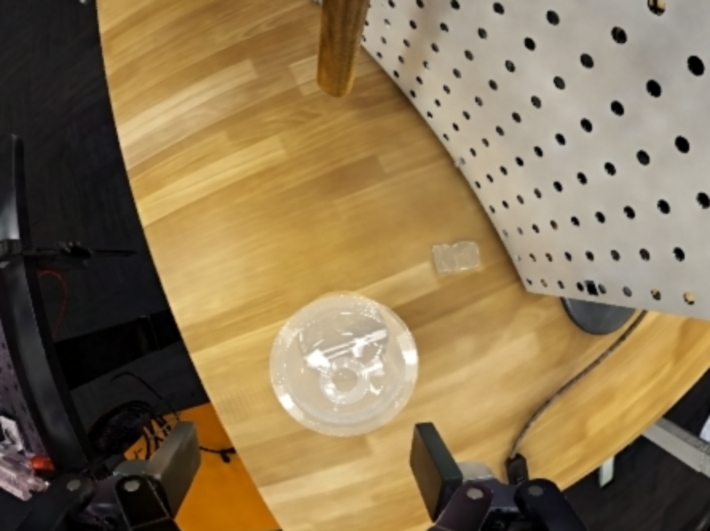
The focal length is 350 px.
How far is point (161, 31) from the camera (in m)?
0.310
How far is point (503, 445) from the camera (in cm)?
29.9
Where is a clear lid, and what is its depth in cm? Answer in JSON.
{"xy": [370, 357], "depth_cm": 19.3}
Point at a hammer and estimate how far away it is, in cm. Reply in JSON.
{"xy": [345, 13], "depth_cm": 15.4}
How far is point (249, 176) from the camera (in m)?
0.308
